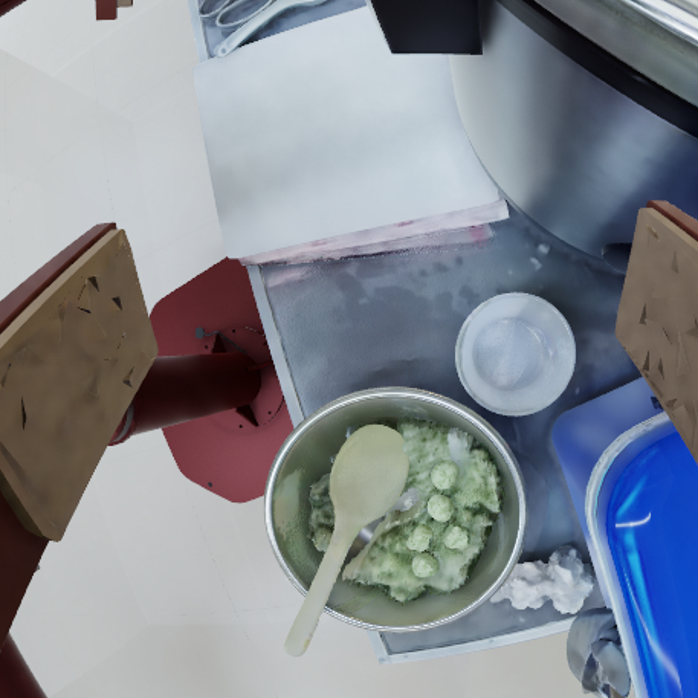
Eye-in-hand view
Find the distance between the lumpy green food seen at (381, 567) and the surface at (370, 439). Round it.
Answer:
12 cm
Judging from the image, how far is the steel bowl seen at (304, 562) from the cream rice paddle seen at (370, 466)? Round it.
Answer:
11 cm
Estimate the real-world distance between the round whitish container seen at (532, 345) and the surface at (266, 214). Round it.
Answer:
28 cm
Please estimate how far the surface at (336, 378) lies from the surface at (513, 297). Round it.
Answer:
18 cm
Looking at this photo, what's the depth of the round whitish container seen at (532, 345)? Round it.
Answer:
44 cm
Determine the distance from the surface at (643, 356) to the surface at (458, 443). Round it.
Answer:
36 cm
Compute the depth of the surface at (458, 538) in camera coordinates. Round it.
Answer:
41 cm
